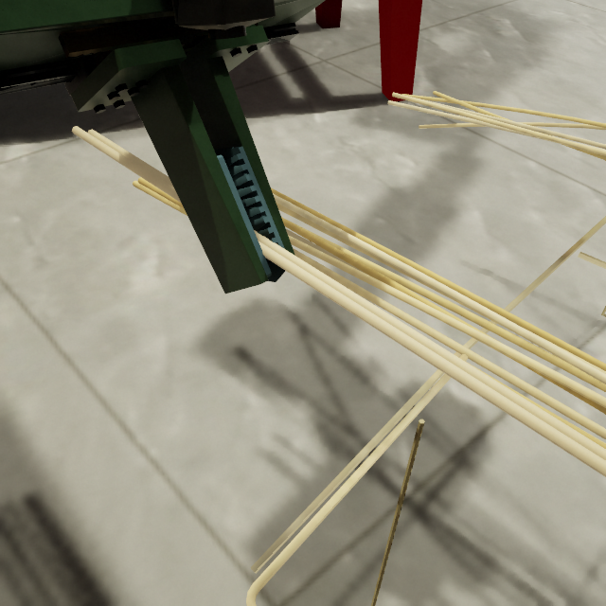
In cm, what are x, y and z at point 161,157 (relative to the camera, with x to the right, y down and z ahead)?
(-5.1, -5.3, 23.9)

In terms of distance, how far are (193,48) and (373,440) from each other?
15.1 centimetres

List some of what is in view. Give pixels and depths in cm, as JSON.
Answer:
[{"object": "thin pale wooden stick", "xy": [339, 298], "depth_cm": 21.6}]

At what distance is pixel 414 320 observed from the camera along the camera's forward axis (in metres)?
0.250

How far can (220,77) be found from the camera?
0.232m

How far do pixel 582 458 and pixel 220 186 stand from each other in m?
0.140

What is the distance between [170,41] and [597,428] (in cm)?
18.5

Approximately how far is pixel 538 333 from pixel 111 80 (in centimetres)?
17.4

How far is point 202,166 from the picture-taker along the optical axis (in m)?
0.225

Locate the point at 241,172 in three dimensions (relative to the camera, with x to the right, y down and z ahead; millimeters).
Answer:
(-22, -47, 237)

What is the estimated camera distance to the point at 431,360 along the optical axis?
0.198 metres

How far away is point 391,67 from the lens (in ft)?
2.539

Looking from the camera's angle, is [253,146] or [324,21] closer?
[253,146]

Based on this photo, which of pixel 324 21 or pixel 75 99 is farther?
pixel 324 21

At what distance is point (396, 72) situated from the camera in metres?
0.780

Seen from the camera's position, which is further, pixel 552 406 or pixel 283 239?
pixel 283 239

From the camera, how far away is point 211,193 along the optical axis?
228mm

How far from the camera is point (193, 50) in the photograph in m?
0.232
